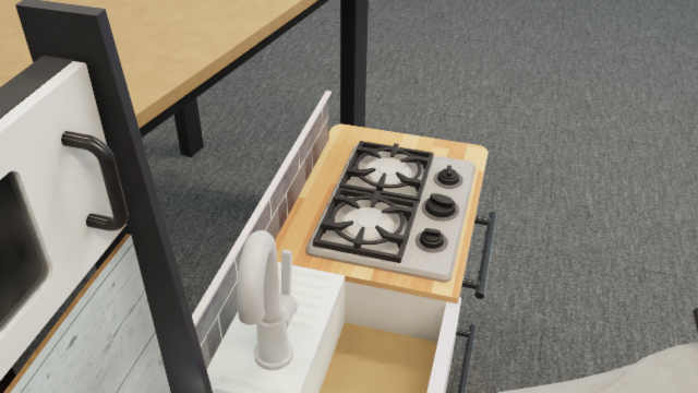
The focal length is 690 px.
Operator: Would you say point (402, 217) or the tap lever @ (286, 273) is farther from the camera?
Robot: point (402, 217)
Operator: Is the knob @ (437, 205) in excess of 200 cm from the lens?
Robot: no
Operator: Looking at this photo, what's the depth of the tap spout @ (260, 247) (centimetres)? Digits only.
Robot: 69.4
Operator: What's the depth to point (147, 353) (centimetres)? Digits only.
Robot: 59.5
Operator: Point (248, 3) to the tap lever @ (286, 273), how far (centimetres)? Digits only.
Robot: 60.0
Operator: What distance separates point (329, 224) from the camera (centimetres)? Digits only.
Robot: 101.4
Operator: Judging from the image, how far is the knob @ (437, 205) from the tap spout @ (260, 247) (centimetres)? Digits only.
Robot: 43.3
